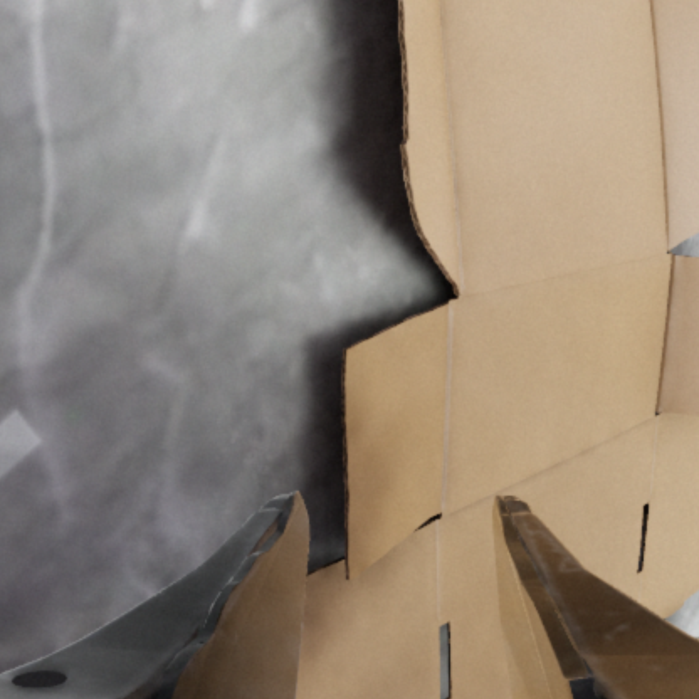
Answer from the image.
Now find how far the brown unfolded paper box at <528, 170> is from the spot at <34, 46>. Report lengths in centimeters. ~12.7 centimeters
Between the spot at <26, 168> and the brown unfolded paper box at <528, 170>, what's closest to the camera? the spot at <26, 168>
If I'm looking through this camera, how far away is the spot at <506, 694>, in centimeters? ~24.4 centimeters
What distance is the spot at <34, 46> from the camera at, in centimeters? ~12.7 centimeters
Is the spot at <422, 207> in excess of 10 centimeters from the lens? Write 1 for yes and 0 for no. 1
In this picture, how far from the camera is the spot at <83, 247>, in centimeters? ~14.1 centimeters
